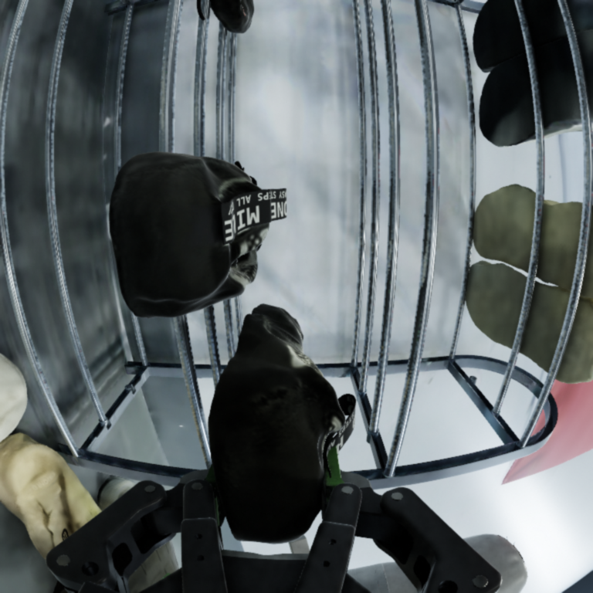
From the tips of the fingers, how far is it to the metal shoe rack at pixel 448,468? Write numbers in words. one hundred ninety-seven millimetres
